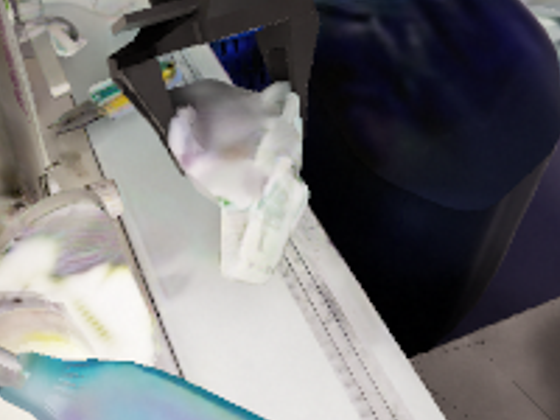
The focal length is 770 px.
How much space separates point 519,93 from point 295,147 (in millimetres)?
603

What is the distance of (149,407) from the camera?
189 mm

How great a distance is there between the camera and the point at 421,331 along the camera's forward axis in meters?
1.168

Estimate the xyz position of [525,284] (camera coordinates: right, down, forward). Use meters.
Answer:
(0.415, 0.123, 1.358)

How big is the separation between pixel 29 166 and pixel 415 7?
30.62 inches

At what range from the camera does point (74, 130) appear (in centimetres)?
59.5

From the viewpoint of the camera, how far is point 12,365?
0.560 feet

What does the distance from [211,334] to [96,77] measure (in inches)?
10.72

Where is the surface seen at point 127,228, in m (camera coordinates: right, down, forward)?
(-0.107, 0.012, 0.532)

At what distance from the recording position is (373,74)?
93.6 centimetres

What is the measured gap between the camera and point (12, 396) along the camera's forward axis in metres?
0.173

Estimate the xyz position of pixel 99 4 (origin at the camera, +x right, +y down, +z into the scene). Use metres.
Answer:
(-0.172, -0.196, 0.708)

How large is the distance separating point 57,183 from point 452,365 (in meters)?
0.599

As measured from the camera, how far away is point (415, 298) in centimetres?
109.6

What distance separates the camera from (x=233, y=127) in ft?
1.463

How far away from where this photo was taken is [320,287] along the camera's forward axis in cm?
50.1
